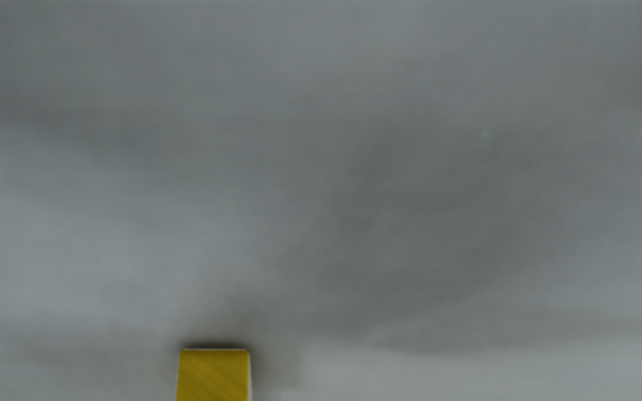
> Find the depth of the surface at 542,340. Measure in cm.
Somewhere near 11 cm.
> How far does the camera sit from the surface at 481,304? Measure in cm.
9 cm from the camera.
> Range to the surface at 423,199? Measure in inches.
3 in or so.
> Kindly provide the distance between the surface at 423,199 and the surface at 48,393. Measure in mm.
Best guess: 92 mm.
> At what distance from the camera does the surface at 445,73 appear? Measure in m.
Its depth is about 0.05 m.
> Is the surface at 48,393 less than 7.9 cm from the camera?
No.
